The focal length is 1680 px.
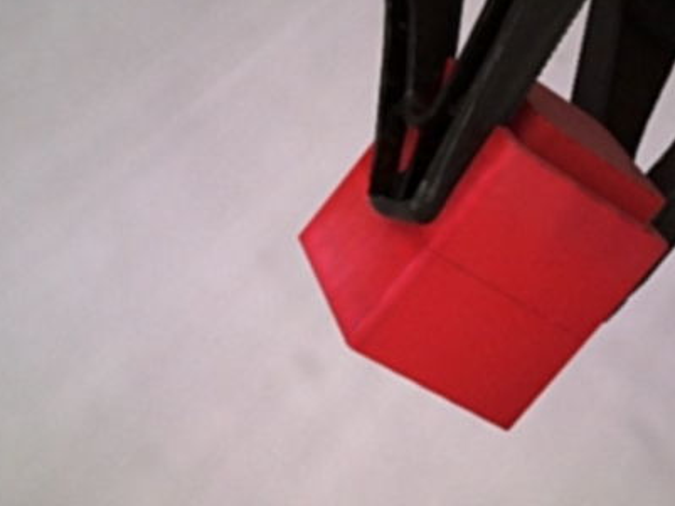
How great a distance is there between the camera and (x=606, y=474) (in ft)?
1.289

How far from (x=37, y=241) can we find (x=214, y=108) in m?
0.060

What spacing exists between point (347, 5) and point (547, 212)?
256mm

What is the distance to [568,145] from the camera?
22.5cm

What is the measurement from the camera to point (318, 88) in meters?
0.460

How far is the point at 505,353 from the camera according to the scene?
0.780 ft

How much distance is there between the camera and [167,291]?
432mm

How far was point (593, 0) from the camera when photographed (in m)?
0.279

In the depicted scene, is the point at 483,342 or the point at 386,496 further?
the point at 386,496

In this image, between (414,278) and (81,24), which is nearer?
(414,278)

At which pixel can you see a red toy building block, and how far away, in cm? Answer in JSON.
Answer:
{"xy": [573, 204], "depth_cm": 22.7}

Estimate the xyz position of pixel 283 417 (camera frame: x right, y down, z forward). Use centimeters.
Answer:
(-1.3, 4.0, 41.0)

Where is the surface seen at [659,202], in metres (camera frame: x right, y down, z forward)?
(0.045, -0.007, 0.234)

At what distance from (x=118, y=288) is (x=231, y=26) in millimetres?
88

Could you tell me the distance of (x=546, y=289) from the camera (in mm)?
234

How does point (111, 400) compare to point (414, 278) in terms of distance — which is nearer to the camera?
point (414, 278)

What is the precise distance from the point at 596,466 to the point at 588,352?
30 millimetres

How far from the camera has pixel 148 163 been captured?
453 mm
